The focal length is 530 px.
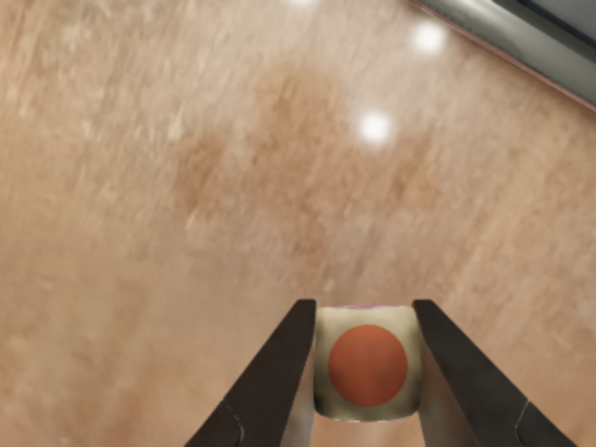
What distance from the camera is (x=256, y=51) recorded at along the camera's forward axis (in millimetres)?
187

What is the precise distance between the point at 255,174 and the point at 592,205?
0.134 meters

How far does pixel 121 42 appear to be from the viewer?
187 millimetres

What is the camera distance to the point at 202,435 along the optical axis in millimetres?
73

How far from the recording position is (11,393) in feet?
0.742

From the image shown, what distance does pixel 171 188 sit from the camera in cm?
20.1

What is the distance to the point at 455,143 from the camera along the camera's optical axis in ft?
0.644

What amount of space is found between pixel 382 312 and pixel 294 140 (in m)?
0.110

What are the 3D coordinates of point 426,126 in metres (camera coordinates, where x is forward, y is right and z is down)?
(0.195, 0.048, -0.036)

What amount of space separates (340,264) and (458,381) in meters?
0.129

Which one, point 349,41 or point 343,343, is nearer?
point 343,343

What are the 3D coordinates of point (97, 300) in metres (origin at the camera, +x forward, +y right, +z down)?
(0.214, -0.079, 0.030)

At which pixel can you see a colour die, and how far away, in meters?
[356,371], 0.098 meters

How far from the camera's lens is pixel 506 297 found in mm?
214

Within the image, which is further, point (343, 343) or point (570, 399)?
point (570, 399)

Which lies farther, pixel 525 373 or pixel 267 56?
pixel 525 373

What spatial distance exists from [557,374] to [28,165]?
9.12 inches

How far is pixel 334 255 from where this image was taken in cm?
20.9
